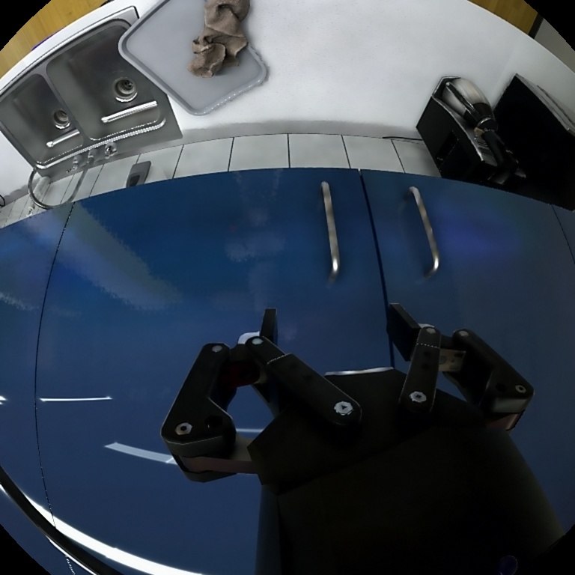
1. How far back from the lens is the faucet spout at <30, 184>? (in inches) Number only.
20.5
2. How far back from the lens is the black coffee maker at <480, 149>? (in inches) Number only.
18.6
3. How far back from the lens is the surface at <96, 165>? (in inches) Number only.
32.8
4. How far back from the lens is the steel coffee carafe at <461, 99>? (in inches) Number only.
18.6
5. How far back from the lens is the surface at <141, 157>? (in inches) Number only.
32.5
